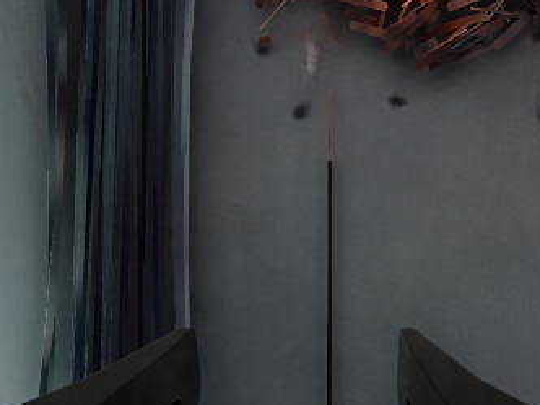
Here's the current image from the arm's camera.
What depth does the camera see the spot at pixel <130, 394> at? 8.6 cm
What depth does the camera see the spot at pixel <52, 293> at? 16.3 cm
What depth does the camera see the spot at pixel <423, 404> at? 8.6 cm
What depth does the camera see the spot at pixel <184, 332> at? 11.4 cm
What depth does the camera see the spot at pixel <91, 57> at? 16.1 cm
